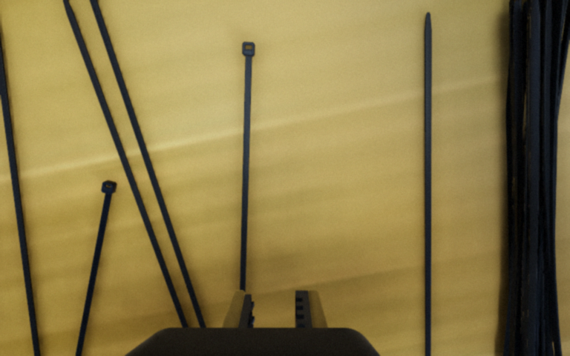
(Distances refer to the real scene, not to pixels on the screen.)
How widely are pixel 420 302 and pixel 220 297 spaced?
0.336 feet

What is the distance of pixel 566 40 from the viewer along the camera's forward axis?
4.78 inches

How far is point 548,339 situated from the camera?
0.147 metres

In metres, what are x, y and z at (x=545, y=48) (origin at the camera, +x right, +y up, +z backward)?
(0.095, 0.047, -0.117)

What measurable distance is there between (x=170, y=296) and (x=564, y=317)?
204mm

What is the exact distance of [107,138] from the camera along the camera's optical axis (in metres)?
0.147

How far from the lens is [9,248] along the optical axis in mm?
159

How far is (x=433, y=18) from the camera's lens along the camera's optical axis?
0.444 ft

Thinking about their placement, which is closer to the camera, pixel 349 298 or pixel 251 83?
pixel 251 83

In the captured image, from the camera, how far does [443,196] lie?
6.02 inches

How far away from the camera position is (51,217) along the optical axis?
15.5 centimetres

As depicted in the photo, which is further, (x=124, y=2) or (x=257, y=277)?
(x=257, y=277)

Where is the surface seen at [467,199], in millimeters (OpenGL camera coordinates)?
(87, -10, -153)

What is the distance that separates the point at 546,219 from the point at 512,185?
0.021 metres

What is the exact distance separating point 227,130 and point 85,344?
0.139m

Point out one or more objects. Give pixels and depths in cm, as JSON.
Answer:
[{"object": "black zip tie", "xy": [249, 54], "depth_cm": 13.4}]

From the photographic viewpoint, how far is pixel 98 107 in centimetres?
14.3
